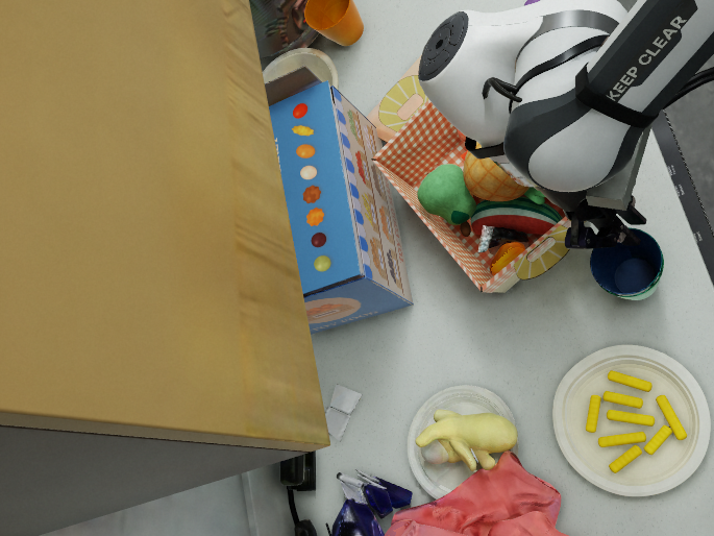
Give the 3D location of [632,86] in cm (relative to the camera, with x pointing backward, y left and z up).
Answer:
(-56.6, -19.5, 12.9)

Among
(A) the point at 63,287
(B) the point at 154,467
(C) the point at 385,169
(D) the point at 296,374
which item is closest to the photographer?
(A) the point at 63,287

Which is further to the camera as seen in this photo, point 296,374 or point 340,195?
point 340,195

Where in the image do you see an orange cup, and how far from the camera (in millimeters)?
(329, 7), 1262 millimeters

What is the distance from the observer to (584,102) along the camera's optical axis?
581 mm

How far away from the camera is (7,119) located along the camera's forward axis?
0.38 meters

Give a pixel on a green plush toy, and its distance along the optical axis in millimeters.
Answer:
(459, 206), 1033 millimeters

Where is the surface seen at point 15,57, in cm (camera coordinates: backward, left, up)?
(-40.2, 17.3, 10.6)

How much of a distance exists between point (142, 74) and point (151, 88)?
1.0 cm

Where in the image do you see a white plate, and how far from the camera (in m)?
(670, 471), 0.913 m

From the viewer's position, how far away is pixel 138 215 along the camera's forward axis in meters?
0.45

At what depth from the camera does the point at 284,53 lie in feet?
4.20

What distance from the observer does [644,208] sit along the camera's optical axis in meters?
1.01

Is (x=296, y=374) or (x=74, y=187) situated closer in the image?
(x=74, y=187)

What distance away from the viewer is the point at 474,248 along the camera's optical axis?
3.584 feet

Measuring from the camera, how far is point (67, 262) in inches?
15.22

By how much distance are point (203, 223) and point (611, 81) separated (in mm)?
303

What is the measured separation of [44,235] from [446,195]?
27.66 inches

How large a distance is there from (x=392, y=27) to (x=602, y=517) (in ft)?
2.54

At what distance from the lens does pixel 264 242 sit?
0.59 metres
